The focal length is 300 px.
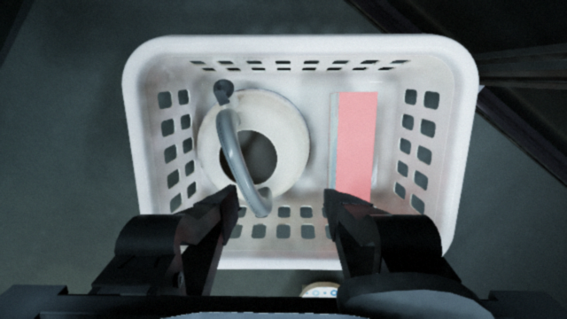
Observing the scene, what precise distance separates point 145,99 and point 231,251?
152mm

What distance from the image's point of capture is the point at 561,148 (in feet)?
1.165

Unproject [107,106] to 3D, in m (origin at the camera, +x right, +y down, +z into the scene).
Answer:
(-0.204, -0.061, 0.348)

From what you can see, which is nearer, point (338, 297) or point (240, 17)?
point (338, 297)

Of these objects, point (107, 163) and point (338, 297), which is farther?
point (107, 163)

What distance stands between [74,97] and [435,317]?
406mm

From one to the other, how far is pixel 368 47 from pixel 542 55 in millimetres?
110

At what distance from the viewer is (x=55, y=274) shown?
41.1cm

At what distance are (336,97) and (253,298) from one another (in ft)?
0.732

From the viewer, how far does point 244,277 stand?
406mm

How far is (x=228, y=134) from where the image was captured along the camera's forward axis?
0.230m

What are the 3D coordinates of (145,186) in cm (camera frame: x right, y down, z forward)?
(-11.6, 2.3, 25.2)

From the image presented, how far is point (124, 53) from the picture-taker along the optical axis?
0.332 meters

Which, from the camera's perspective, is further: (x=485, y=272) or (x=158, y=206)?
(x=485, y=272)

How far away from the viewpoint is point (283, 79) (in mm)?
329

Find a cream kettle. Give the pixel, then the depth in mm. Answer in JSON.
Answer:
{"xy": [240, 141], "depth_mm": 347}

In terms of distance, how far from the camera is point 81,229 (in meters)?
0.392

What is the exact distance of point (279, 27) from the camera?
32.1cm
